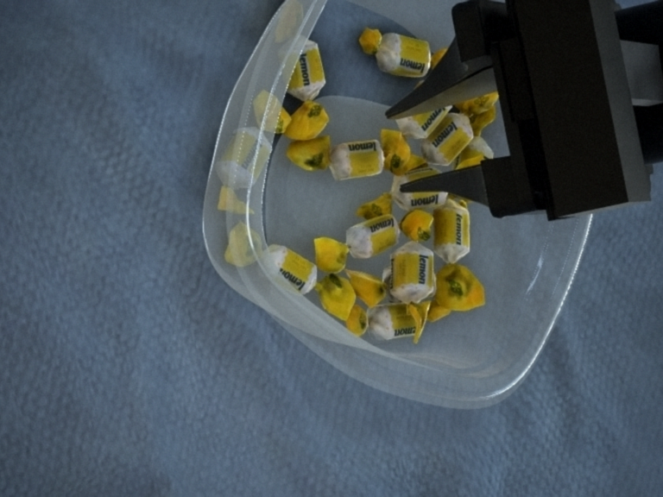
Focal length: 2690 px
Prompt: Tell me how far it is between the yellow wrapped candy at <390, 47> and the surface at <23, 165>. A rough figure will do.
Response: 17 cm

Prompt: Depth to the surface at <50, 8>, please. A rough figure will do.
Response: 101 cm

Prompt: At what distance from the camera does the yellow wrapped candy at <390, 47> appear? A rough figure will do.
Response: 110 cm

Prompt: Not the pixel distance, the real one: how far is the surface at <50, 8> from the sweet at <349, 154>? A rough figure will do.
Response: 14 cm

